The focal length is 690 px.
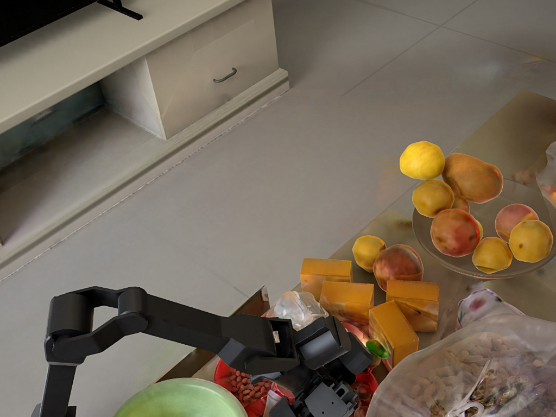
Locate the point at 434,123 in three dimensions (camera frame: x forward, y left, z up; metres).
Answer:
(2.469, -0.562, 0.305)

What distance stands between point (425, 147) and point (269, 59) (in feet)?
4.63

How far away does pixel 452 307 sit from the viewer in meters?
1.29

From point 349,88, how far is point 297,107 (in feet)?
0.75

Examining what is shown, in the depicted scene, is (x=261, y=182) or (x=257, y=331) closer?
(x=257, y=331)

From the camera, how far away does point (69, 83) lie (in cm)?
200.1

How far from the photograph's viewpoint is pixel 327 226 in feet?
7.00

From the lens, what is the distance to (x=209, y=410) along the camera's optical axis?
3.778ft

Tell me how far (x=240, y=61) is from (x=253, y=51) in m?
0.07

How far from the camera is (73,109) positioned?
2501 mm

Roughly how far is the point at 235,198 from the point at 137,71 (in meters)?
0.53

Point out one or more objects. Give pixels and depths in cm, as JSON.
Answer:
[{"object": "apple", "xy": [536, 244], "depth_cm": 118.6}, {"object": "round reddish fruit", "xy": [455, 234], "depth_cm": 123.5}, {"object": "large orange fruit", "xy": [481, 176], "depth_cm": 131.8}]

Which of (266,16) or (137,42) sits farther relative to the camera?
(266,16)

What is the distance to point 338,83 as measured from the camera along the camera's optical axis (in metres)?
2.72

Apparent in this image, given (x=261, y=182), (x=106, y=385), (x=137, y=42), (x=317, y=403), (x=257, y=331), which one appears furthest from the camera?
(x=261, y=182)

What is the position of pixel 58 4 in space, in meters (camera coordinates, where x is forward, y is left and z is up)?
(2.129, 0.678, 0.631)

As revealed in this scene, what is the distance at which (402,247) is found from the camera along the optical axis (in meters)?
1.28

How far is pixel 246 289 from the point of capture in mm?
1978
